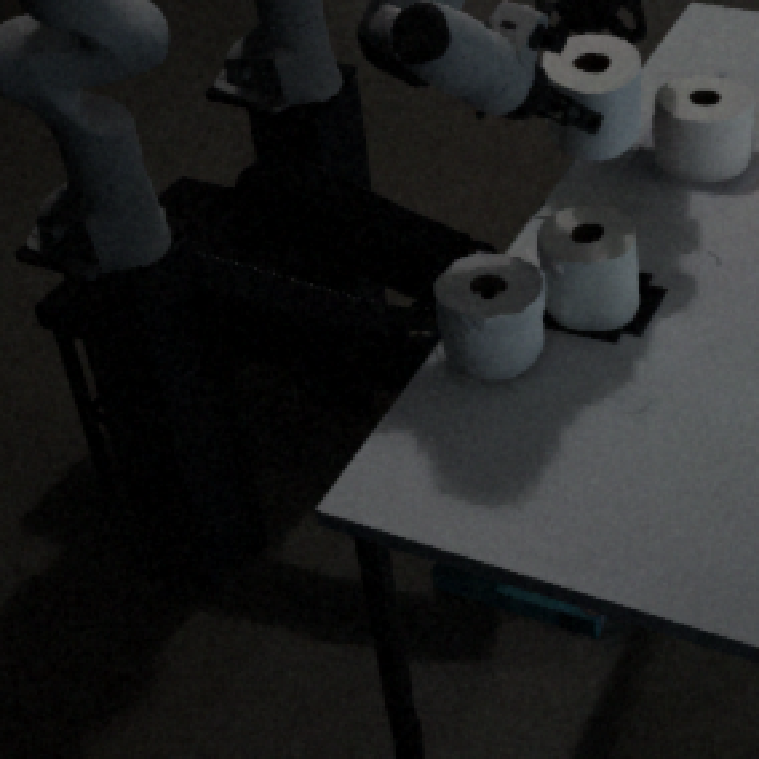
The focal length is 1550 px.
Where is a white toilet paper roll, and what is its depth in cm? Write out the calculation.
Location: (685, 140)
Edge pixels: (702, 74), (702, 181)
Size in pixels = 181 - 74 = 107 px
Actual size ≈ 15.7 cm
Depth = focal length × actual size / size in pixels = 1550 × 15.7 / 107 = 227.4 cm
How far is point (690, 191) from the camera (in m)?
2.179
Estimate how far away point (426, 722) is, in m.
2.410
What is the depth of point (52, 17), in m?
1.964
